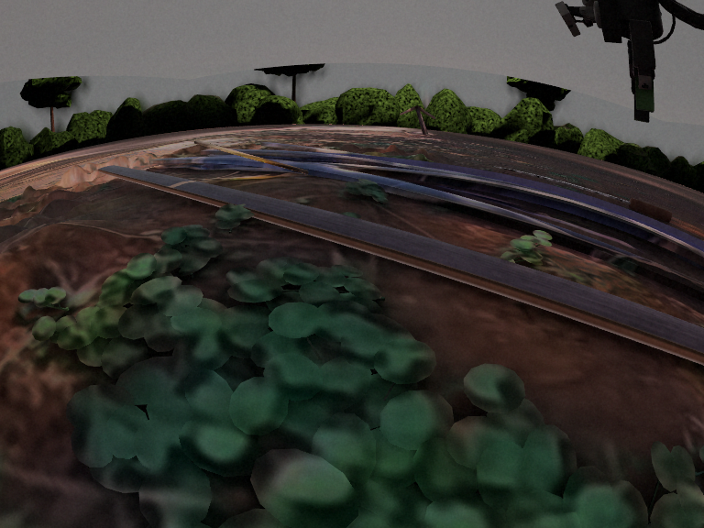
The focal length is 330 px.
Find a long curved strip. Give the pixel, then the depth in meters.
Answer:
(684, 248), 0.141 meters

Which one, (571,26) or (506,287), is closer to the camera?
(506,287)

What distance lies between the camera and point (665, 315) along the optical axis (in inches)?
3.75

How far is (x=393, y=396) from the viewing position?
72 millimetres

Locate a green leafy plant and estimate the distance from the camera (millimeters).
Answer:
(521, 435), 58 millimeters

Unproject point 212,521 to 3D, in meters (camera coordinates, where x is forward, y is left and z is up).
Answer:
(0.043, 0.025, -0.047)

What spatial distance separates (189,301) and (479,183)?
0.23 meters

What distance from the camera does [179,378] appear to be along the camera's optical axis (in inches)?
2.76

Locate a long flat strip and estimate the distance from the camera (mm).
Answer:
(355, 234), 155 mm

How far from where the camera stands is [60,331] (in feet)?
0.25

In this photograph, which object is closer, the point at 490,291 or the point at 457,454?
the point at 457,454

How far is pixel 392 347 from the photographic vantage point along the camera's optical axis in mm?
84

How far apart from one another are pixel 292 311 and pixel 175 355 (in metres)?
0.04

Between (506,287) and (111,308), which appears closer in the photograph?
(111,308)

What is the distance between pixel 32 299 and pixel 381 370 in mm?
143

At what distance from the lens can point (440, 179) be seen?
0.27 metres

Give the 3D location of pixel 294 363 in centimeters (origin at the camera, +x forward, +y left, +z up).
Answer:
(7.7, 1.4, -2.4)

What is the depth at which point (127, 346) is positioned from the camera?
8.1 centimetres

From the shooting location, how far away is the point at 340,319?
93mm

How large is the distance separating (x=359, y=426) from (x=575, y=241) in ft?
0.65
